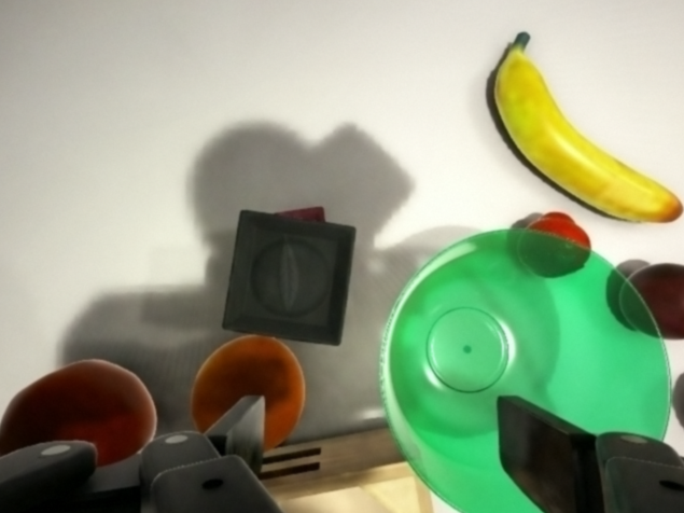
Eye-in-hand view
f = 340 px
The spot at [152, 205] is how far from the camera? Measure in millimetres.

267

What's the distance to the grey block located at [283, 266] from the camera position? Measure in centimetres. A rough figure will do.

16

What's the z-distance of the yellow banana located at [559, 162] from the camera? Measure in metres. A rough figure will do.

0.25

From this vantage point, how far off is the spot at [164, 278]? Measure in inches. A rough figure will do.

10

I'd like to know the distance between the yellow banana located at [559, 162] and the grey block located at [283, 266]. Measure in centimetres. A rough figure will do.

22

